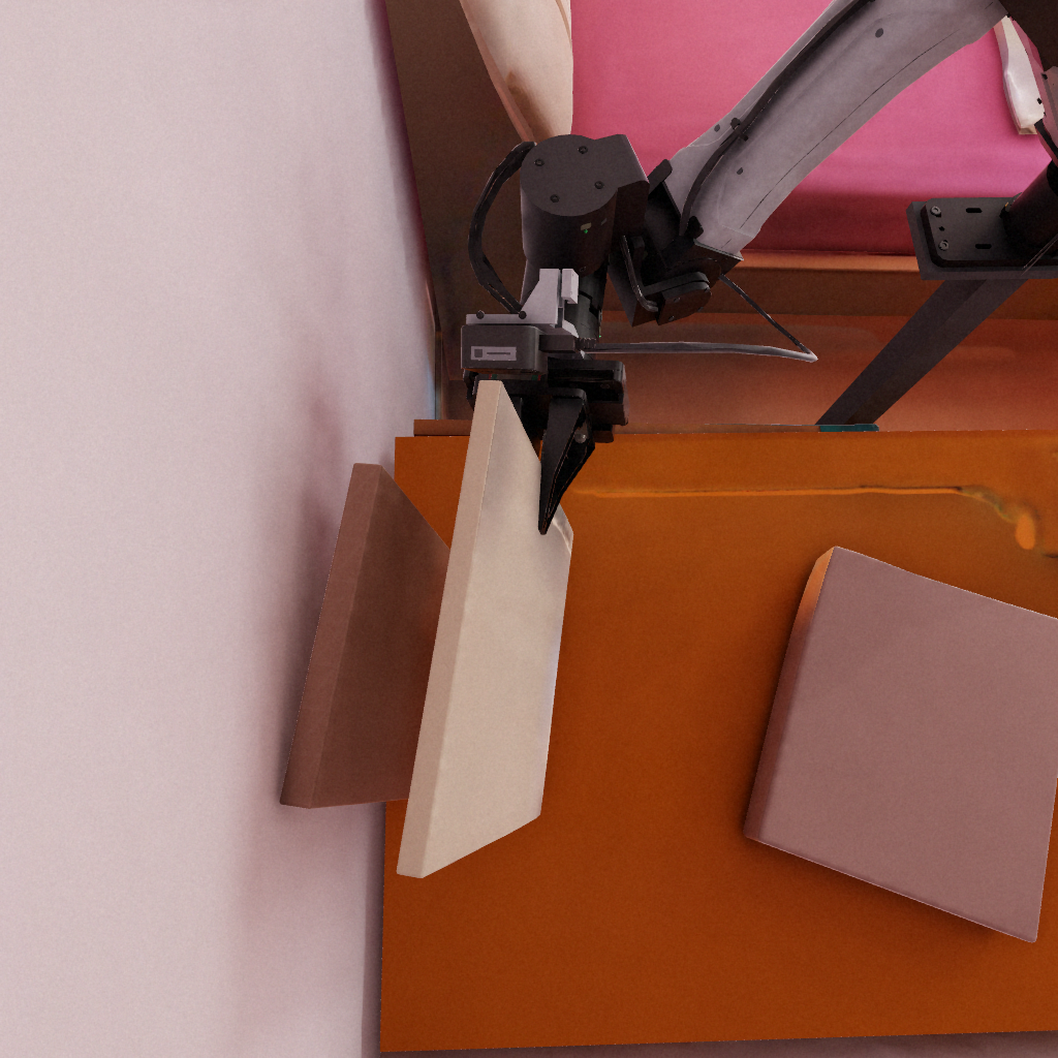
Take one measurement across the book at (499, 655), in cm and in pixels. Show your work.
Actual span ~ 21.7 cm
Edge pixels: (465, 856), (534, 450)
Span in pixels = sqrt((534 - 465)**2 + (856 - 450)**2) = 412 px
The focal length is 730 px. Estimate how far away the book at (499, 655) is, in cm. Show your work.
Distance = focal length * actual span / span in pixels = 730 * 21.7 / 412 = 38.4 cm
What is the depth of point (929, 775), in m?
0.55
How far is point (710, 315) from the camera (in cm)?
143.6
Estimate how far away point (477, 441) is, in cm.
34.0
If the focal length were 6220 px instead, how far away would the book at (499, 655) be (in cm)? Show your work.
Distance = focal length * actual span / span in pixels = 6220 * 21.7 / 412 = 327.6 cm
